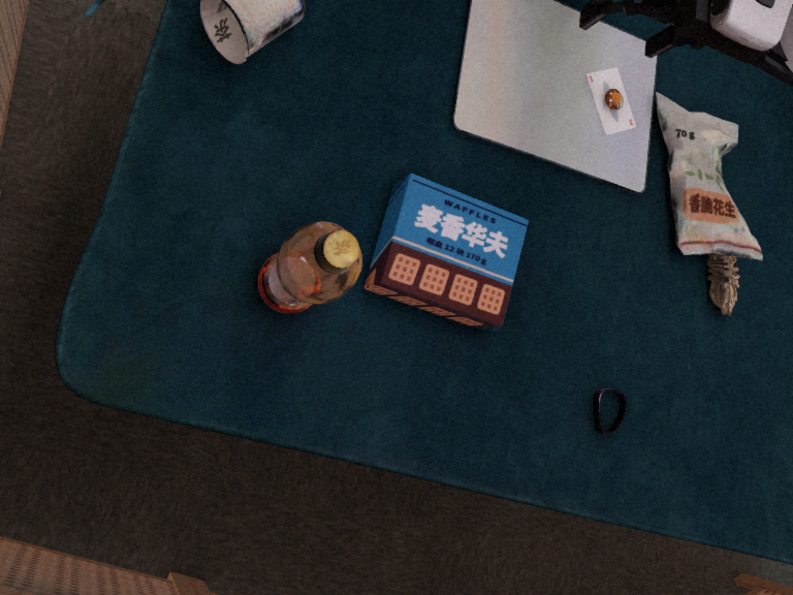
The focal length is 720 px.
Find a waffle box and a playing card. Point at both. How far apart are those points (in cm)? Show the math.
Waffle box: pixel (446, 259), depth ≈ 80.7 cm
Playing card: pixel (624, 117), depth ≈ 99.2 cm
Gap across the image ≈ 33.0 cm
Depth gap = 99.2 - 80.7 = 18.5 cm
Total distance = sqrt(gap across the image^2 + depth gap^2) = sqrt(33.0^2 + 18.5^2) = 37.8 cm
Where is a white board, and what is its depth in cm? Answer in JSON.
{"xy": [503, 51], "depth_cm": 92.7}
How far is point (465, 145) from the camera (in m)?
0.90
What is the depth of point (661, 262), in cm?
99.6
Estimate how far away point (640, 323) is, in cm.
96.9
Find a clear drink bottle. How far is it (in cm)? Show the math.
Location: (291, 276)
Edges: (282, 243), (337, 298)
Apparent size = sqrt((337 - 282)^2 + (298 - 243)^2) = 78 px
True size ≈ 6.9 cm
Distance = focal length * true size / apparent size = 720 * 6.9 / 78 = 63.7 cm
